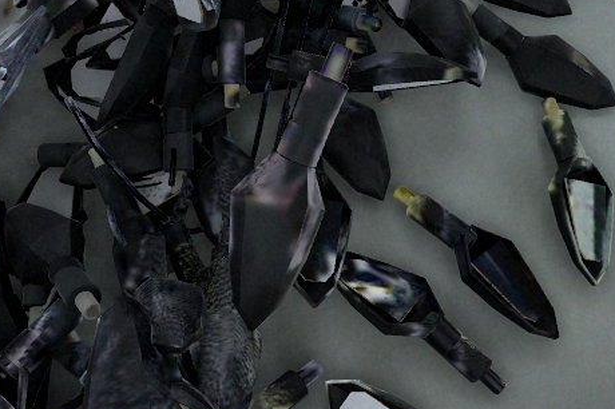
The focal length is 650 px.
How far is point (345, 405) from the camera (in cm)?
35.5
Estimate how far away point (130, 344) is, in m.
0.291
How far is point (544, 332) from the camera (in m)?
0.364
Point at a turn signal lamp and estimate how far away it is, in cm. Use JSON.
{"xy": [587, 235], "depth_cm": 38.4}
